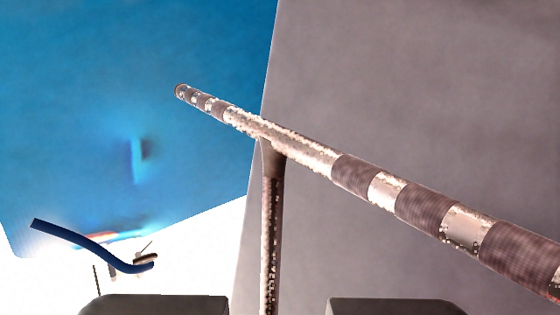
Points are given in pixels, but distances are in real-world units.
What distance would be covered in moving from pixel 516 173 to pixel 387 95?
5.0 cm

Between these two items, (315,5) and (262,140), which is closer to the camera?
(262,140)

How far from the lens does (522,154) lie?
90 mm

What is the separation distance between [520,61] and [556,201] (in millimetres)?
37

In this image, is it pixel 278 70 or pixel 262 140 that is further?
pixel 278 70

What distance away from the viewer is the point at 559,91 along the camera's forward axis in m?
0.081

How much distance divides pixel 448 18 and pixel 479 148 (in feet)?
0.132

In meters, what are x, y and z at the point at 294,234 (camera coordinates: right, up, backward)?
(0.009, -0.046, -0.199)

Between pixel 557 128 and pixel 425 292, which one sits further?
pixel 425 292

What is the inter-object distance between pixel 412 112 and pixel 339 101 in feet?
0.127

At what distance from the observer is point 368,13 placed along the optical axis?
0.420ft

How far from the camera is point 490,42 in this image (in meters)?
0.093

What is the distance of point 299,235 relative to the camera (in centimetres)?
19.4

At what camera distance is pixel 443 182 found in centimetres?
11.1

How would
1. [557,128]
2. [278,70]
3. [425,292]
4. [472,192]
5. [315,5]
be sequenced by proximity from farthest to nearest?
[278,70] → [315,5] → [425,292] → [472,192] → [557,128]

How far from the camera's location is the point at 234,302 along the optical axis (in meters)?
0.308

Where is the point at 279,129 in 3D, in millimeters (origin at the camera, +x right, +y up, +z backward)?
(0, 8, -94)

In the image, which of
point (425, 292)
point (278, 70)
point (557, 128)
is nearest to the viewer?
point (557, 128)

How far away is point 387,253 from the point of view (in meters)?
0.137

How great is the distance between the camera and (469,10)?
97mm

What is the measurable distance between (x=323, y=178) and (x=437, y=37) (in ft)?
0.272

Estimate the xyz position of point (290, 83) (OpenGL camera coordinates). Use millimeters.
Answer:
(6, 40, -180)
